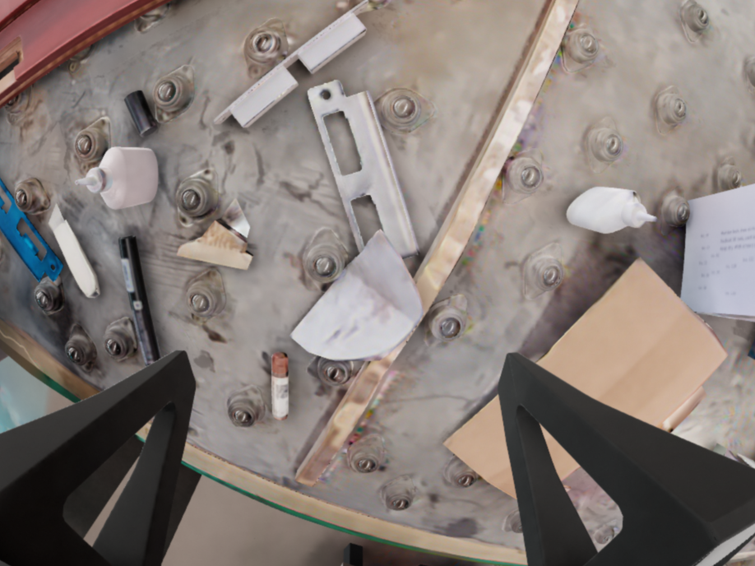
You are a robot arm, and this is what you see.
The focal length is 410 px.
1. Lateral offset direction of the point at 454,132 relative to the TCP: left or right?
right
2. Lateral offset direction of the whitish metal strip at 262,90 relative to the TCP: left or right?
left
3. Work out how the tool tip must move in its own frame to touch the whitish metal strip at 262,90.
left by 5.7 cm, up by 5.6 cm, forward by 18.6 cm
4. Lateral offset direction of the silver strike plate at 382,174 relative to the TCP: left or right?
right
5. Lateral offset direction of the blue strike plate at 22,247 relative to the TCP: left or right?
left
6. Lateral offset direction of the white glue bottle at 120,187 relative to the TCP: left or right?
left
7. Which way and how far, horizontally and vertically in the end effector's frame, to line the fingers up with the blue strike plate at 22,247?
left by 29.1 cm, down by 5.2 cm
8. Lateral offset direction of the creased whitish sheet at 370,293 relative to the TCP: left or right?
right
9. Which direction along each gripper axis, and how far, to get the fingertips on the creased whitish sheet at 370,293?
right by 1.3 cm, down by 7.6 cm, forward by 15.6 cm
